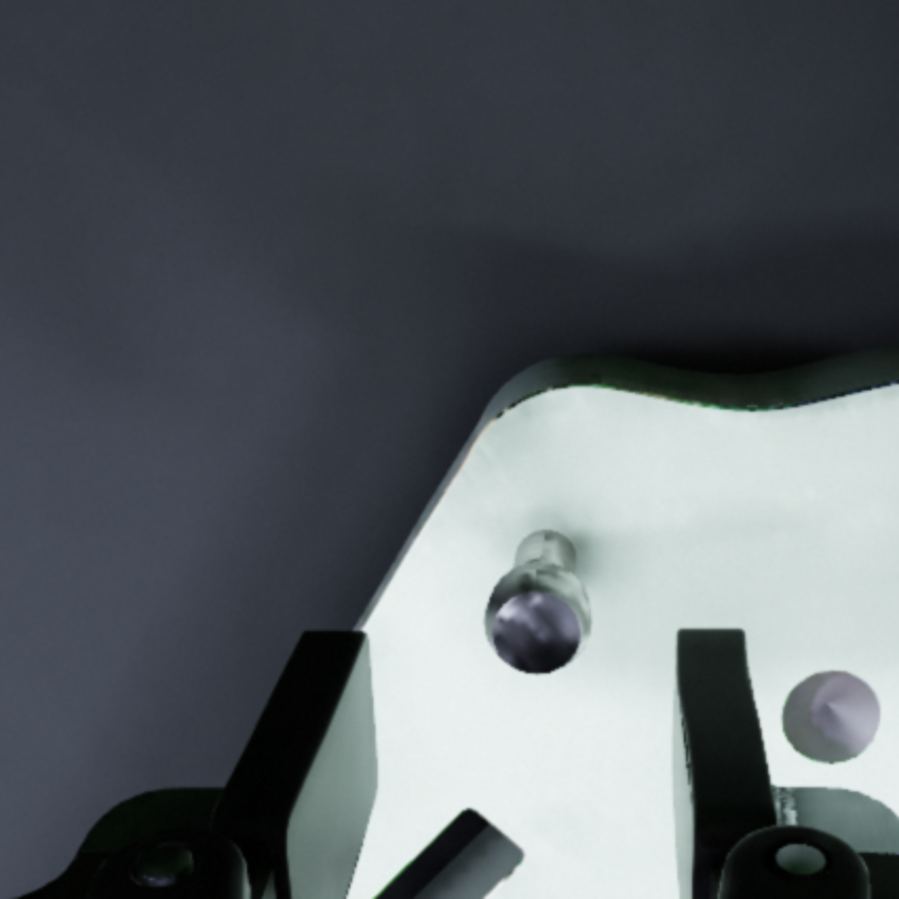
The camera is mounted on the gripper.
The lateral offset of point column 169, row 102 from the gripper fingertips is 5 cm to the left.
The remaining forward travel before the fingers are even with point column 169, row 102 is 5 cm.
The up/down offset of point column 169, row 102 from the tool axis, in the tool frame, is 6 cm up.
